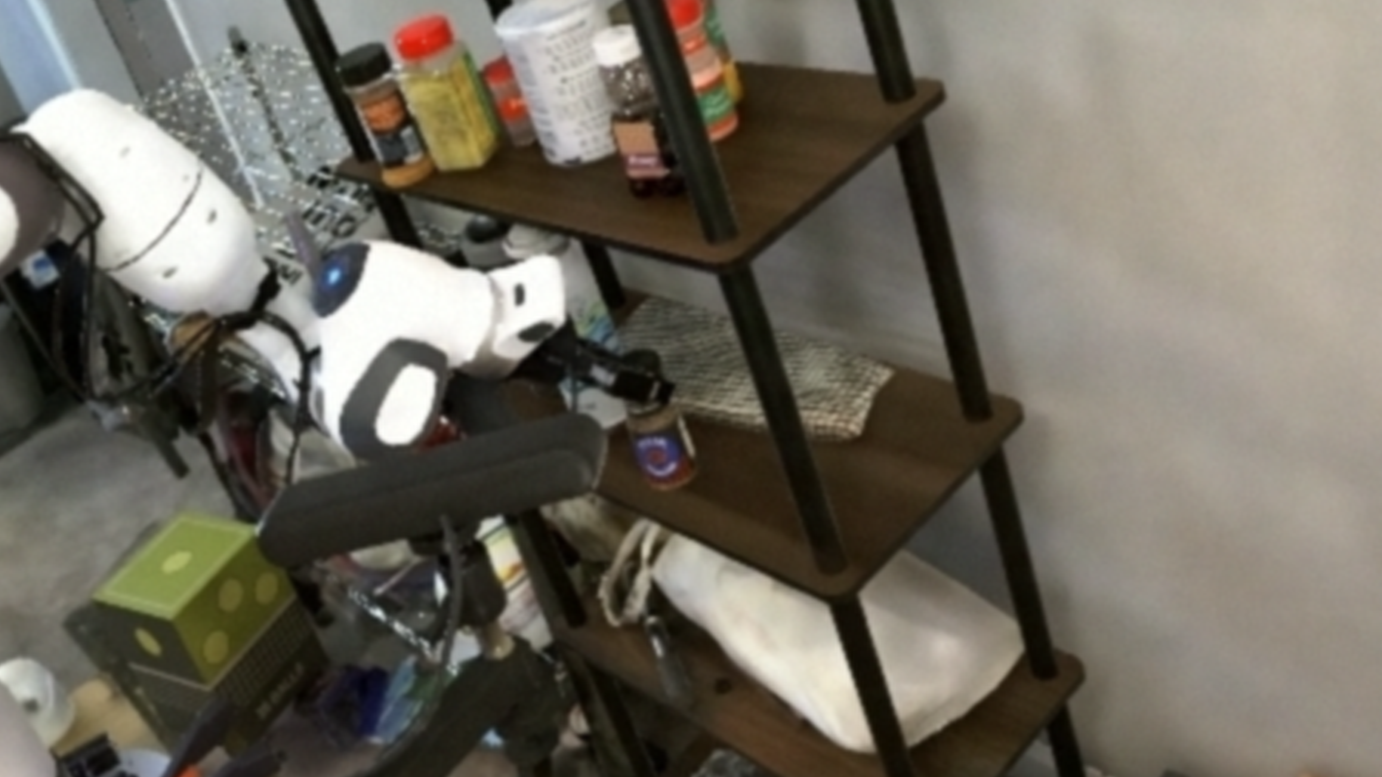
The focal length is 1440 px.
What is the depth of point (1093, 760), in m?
1.74
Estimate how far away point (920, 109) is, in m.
1.21
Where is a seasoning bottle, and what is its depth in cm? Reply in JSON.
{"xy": [445, 118], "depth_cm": 139.9}
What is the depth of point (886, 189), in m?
1.51
